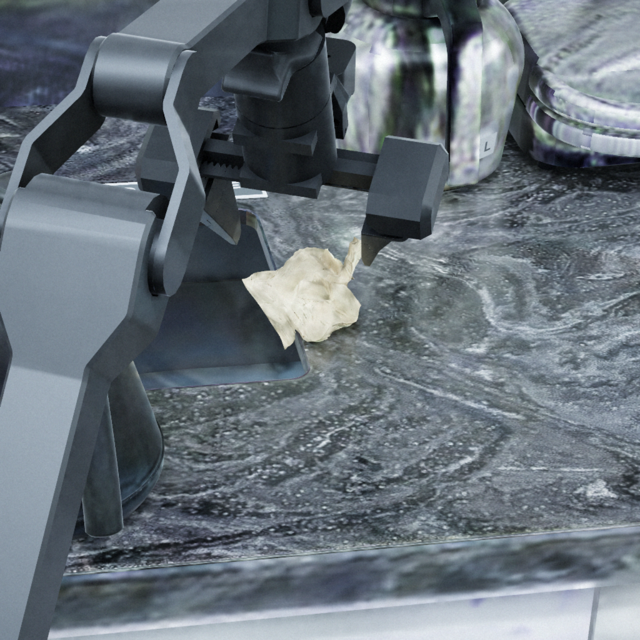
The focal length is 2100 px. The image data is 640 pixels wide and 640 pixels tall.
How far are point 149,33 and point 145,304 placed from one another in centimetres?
14.0

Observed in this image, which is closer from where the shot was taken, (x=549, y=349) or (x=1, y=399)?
(x=1, y=399)

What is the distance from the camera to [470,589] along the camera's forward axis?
1.216 metres

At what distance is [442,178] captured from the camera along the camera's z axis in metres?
1.278

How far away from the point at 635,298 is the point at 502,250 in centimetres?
10.6

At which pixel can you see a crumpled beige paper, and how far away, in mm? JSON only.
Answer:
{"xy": [321, 294], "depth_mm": 1390}

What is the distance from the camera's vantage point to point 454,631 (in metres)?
1.249

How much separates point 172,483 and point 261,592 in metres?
0.091

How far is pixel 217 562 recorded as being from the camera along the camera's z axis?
1171 millimetres

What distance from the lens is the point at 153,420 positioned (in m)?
1.219

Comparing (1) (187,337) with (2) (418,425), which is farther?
(1) (187,337)

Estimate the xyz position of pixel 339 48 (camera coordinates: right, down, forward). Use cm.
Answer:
(1.2, -16.9, 130.4)

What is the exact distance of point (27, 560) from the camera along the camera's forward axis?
92.7 centimetres

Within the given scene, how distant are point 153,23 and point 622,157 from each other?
0.643 meters

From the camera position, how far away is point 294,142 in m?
1.225

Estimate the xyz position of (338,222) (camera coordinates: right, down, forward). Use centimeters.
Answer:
(1.3, -7.1, 151.8)

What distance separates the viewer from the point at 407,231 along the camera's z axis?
1265 mm

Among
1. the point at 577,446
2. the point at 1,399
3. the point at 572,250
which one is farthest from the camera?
the point at 572,250
